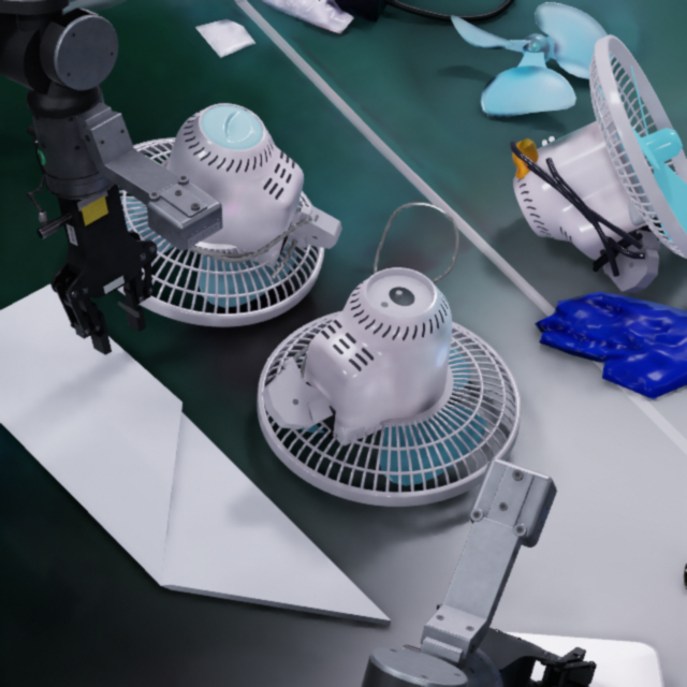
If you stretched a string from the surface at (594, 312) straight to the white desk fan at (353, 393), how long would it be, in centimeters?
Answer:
30 cm
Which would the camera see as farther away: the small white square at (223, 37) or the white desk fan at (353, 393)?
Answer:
the small white square
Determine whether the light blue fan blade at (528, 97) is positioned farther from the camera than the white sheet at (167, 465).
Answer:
yes
